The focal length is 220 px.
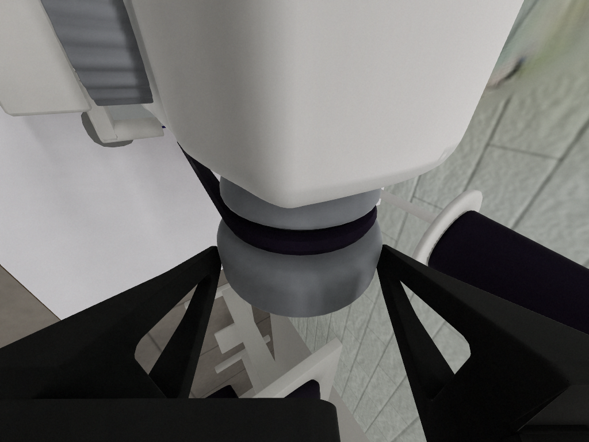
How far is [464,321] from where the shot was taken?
0.060 metres

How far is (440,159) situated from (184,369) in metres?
0.116

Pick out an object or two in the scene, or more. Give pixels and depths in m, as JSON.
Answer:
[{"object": "grey ribbed block", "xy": [92, 35], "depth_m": 0.063}]

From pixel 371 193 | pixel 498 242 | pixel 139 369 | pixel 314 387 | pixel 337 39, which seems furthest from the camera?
pixel 314 387

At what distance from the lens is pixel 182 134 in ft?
0.211

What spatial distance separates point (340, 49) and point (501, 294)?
0.611 feet

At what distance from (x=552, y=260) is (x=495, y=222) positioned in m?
0.038

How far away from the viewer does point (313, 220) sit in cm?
7.6

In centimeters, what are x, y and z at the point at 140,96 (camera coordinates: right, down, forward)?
(-5.9, -4.7, 8.2)

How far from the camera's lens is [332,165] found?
0.043 meters

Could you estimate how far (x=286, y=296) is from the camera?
90 mm

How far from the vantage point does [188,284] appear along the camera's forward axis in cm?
8.5

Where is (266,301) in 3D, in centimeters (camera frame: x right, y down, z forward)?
(-1.2, 3.6, 9.5)

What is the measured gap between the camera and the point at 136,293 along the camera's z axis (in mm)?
66

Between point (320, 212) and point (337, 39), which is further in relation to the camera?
point (320, 212)

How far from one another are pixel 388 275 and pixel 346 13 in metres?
0.101

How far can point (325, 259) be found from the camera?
0.091 m

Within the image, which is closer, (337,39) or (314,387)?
(337,39)
